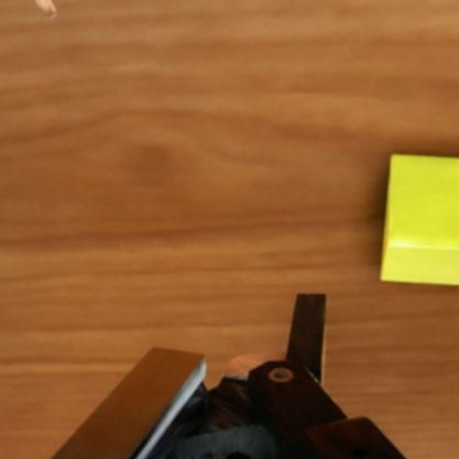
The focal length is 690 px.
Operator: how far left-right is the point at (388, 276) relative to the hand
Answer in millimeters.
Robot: 13 mm left.
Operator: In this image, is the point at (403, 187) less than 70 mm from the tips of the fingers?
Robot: Yes.
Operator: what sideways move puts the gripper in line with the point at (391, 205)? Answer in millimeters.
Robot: 14 mm left.
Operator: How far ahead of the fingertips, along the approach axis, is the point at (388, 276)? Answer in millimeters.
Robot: 38 mm.
